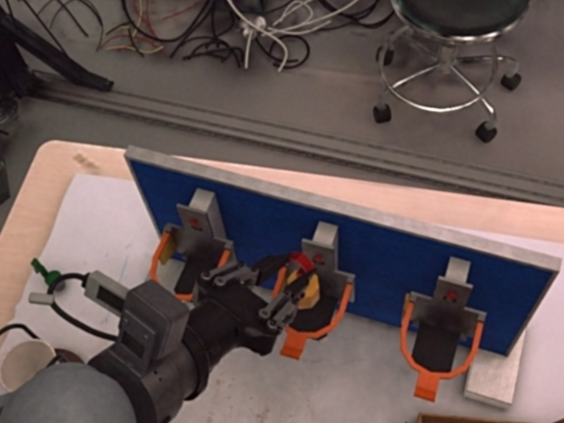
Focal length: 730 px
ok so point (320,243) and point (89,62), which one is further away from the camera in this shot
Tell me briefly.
point (89,62)
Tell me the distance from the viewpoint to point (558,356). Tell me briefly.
The depth is 99.1 cm.
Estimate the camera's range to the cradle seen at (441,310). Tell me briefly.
About 82.5 cm from the camera.
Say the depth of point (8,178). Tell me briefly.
197.6 cm.
